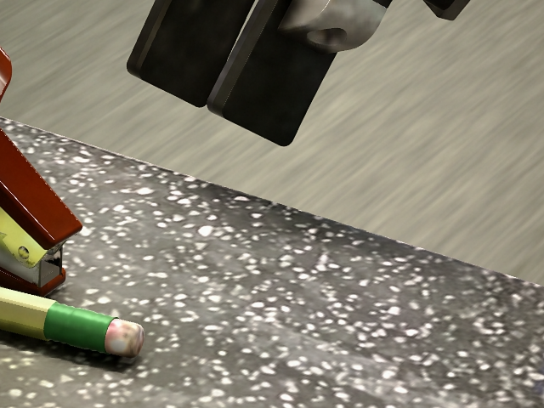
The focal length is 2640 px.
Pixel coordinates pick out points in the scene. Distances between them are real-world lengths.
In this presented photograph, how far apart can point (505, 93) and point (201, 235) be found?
6.655ft

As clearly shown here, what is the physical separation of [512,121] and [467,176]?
12.5cm

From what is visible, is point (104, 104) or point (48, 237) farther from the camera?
point (104, 104)

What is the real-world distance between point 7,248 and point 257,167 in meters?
1.89

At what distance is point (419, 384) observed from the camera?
52.2 centimetres

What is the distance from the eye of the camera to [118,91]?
2.57 meters

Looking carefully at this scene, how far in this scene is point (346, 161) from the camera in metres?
2.45

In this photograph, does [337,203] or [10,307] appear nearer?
[10,307]

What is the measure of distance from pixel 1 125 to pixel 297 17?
81 mm

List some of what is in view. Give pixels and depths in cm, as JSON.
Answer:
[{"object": "pencil", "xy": [80, 334], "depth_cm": 52.5}]

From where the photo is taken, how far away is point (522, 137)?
8.211 ft

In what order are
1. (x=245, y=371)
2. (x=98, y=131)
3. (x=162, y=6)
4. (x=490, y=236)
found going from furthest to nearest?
(x=98, y=131) > (x=490, y=236) > (x=162, y=6) > (x=245, y=371)

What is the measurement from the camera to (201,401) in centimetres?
51.5

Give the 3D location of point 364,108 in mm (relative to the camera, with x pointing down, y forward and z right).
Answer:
(-92, 2547, 89)

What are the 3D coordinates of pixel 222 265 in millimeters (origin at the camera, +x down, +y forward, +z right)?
(13, 561, -11)

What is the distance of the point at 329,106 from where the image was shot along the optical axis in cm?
254.9

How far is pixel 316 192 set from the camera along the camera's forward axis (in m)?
2.40

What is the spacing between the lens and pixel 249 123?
1.927 feet
